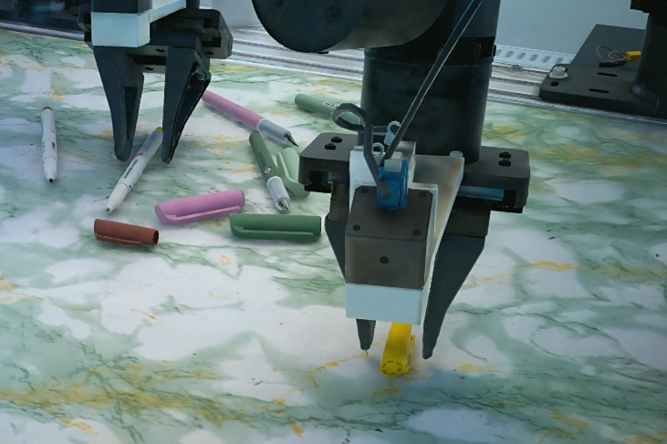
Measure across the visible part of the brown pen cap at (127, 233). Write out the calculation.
Real size ≈ 4.1 cm
Edges: (94, 228), (158, 239)
Size in pixels = sqrt((158 - 94)^2 + (239 - 228)^2) = 65 px
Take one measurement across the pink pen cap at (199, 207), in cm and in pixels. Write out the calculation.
Real size ≈ 5.8 cm
Edges: (157, 216), (244, 199)
Size in pixels = sqrt((244 - 157)^2 + (216 - 199)^2) = 89 px
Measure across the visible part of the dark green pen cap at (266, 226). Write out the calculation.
Real size ≈ 5.6 cm
Edges: (230, 225), (321, 228)
Size in pixels = sqrt((321 - 230)^2 + (228 - 225)^2) = 91 px
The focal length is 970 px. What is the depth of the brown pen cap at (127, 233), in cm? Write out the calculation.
Depth = focal length * real size / size in pixels = 970 * 4.1 / 65 = 61.2 cm
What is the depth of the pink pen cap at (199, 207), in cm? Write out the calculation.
Depth = focal length * real size / size in pixels = 970 * 5.8 / 89 = 63.2 cm
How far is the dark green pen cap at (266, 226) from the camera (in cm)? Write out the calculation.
Depth = focal length * real size / size in pixels = 970 * 5.6 / 91 = 59.7 cm
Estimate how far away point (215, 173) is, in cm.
68.7
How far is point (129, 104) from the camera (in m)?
0.719
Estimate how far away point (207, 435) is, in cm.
45.0
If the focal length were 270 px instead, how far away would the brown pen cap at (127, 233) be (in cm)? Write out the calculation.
Depth = focal length * real size / size in pixels = 270 * 4.1 / 65 = 17.0 cm
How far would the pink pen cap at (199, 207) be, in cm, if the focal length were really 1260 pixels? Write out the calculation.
Depth = focal length * real size / size in pixels = 1260 * 5.8 / 89 = 82.1 cm
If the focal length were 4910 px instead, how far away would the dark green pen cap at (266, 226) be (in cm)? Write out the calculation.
Depth = focal length * real size / size in pixels = 4910 * 5.6 / 91 = 302.2 cm
